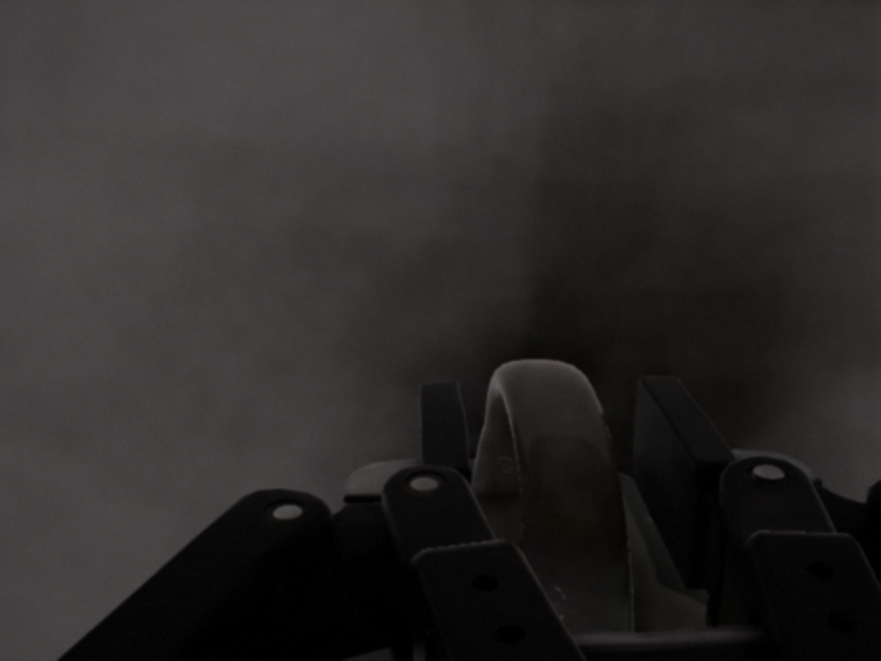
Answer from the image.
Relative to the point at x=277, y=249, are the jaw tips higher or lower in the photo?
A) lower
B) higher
A)
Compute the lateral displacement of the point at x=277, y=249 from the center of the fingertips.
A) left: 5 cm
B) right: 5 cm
A)
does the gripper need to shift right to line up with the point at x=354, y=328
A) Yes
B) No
B)
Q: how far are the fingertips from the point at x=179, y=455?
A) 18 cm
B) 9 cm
B)
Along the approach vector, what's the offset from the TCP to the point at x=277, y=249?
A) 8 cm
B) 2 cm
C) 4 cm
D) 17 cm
C)
